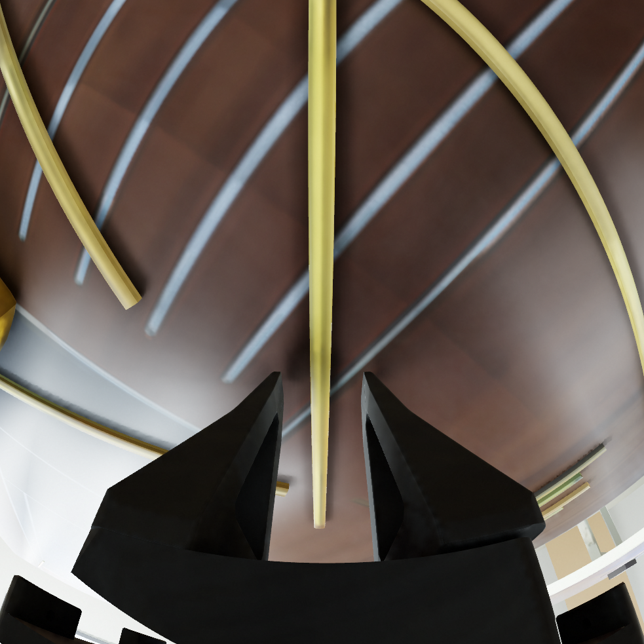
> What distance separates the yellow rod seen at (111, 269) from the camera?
about 9 centimeters
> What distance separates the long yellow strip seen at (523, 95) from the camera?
about 6 centimeters
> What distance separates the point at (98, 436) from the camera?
about 14 centimeters
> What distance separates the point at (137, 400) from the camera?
about 13 centimeters
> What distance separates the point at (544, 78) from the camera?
about 6 centimeters
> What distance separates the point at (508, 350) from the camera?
about 11 centimeters
